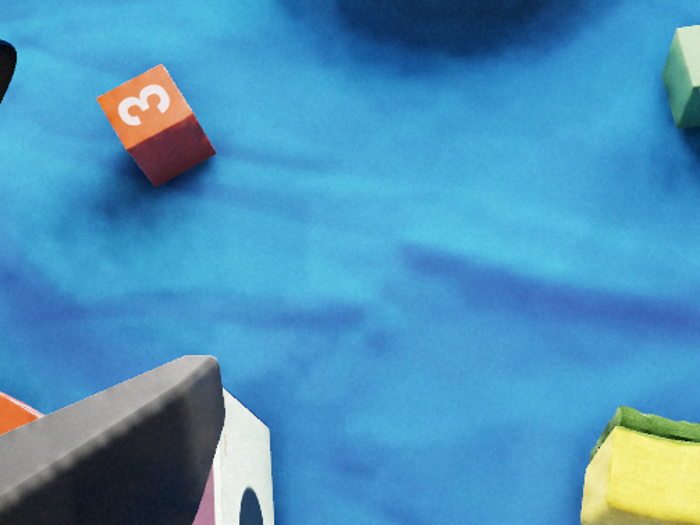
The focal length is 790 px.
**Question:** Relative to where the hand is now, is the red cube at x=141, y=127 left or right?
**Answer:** Left.

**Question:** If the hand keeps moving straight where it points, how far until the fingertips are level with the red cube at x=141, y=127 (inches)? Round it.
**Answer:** Around 8 in.

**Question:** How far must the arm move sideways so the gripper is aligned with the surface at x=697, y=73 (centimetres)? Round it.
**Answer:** Right: 8 cm.

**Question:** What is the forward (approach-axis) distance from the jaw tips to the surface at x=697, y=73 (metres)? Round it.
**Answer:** Around 0.23 m.

